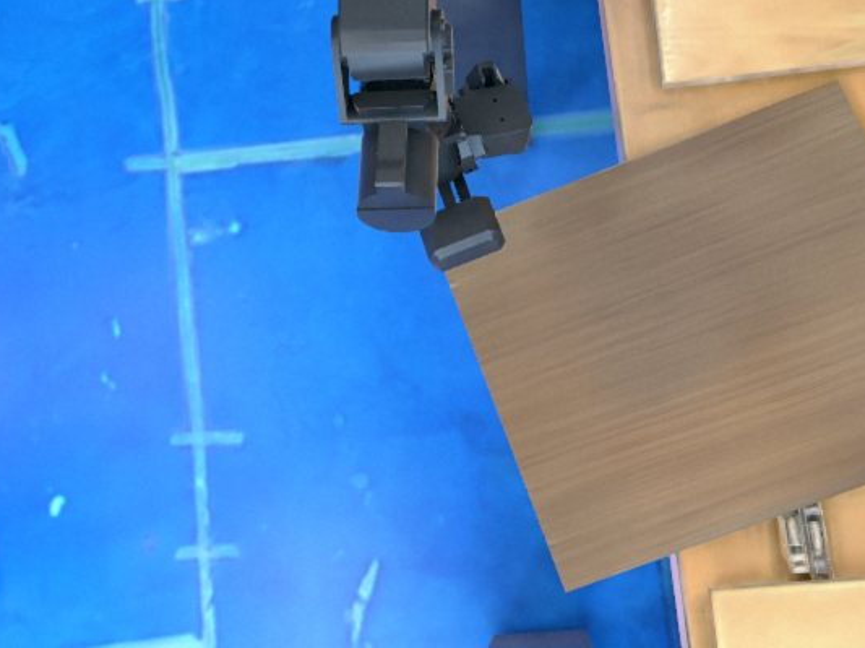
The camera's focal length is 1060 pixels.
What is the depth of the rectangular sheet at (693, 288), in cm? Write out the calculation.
Physical size ≈ 36.8 cm
Edge pixels: (642, 154), (779, 516)
Size in pixels = √((779 - 642)² + (516 - 154)²) = 387 px
Depth = focal length · physical size / size in pixels = 1060 · 36.8 / 387 = 100.8 cm
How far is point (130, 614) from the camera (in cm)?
169.0
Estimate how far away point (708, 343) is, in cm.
100.6
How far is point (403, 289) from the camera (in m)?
1.722
